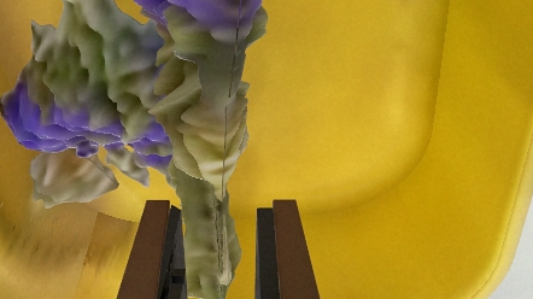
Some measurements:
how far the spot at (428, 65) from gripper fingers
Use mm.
114 millimetres from the fingertips.
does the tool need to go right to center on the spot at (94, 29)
no
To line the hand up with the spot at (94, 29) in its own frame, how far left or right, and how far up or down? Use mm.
Shift 36 millimetres left and 16 millimetres up.
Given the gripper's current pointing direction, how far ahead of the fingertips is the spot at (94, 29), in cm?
Approx. 7 centimetres.
